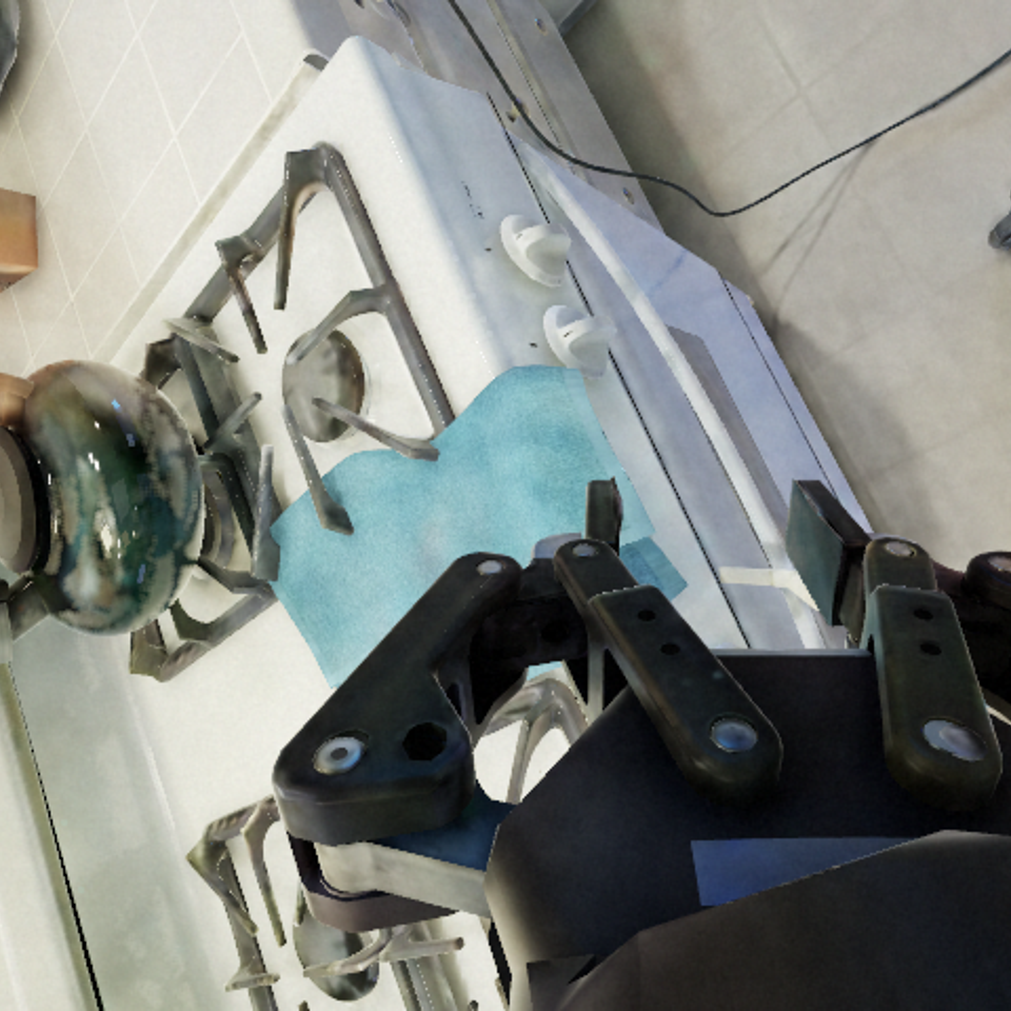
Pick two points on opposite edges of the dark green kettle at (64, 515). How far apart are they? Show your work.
Actual span ≈ 20.0 cm
Edge pixels: (64, 360), (64, 625)
Apparent span = 625 − 360 = 265 px
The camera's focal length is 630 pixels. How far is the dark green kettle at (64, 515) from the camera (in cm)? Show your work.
Distance from the camera = focal length × actual span / apparent span = 630 × 20.0 / 265 = 47.5 cm
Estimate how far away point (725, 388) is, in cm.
70.7
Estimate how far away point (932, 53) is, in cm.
104.7
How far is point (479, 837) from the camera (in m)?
0.078
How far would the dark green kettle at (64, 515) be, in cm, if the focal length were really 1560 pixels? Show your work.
Distance from the camera = focal length × actual span / apparent span = 1560 × 20.0 / 265 = 117.7 cm
